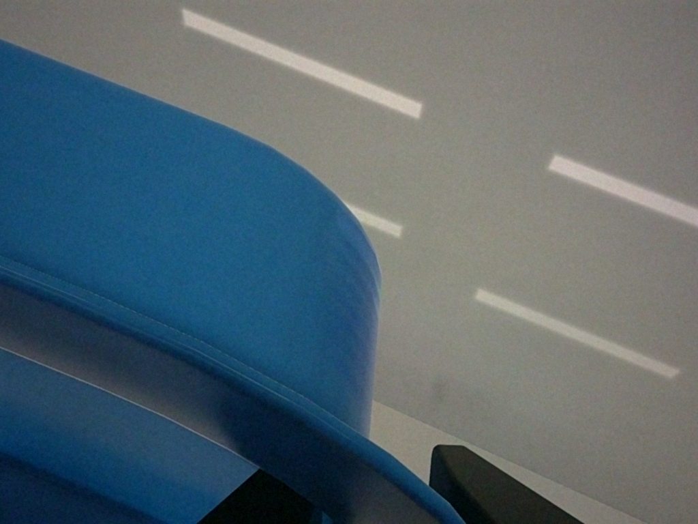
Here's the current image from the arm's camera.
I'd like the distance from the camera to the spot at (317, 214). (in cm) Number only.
8.7
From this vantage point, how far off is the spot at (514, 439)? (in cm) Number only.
44.8
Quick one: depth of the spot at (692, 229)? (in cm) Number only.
43.5
